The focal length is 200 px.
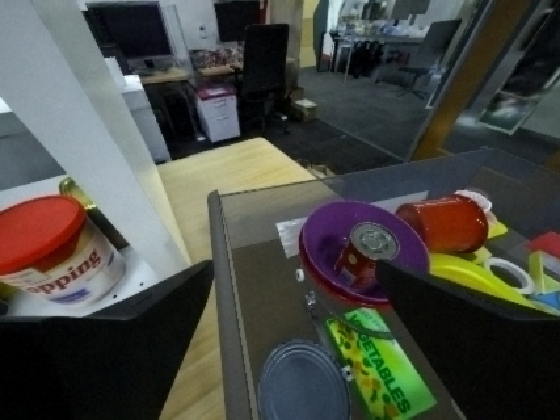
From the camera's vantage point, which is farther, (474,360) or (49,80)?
(49,80)

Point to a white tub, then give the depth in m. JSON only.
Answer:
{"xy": [83, 272], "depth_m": 0.198}

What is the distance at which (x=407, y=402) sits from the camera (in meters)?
0.200

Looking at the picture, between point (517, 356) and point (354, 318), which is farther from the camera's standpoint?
point (354, 318)

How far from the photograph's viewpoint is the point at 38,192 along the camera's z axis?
0.370m

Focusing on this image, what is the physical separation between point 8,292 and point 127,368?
35.7cm

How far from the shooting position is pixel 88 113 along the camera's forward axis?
0.118 metres

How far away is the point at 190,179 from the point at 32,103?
1.268 ft

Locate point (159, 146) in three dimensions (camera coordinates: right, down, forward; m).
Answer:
(-0.427, -0.220, 0.654)

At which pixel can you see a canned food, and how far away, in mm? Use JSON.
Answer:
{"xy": [358, 256], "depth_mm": 243}

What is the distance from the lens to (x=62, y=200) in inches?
7.88

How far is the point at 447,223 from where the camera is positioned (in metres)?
0.293

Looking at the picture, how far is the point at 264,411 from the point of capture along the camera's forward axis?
0.583 ft

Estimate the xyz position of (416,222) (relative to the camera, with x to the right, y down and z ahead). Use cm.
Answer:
(19.7, 1.9, 31.2)

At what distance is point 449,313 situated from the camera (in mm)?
70

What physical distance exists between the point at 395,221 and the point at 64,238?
1.303ft

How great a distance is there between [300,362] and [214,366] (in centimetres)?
10.4

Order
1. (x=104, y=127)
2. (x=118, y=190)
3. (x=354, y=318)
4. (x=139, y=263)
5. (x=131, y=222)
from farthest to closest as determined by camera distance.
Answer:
1. (x=139, y=263)
2. (x=354, y=318)
3. (x=131, y=222)
4. (x=118, y=190)
5. (x=104, y=127)

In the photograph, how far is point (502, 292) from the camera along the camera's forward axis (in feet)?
0.901
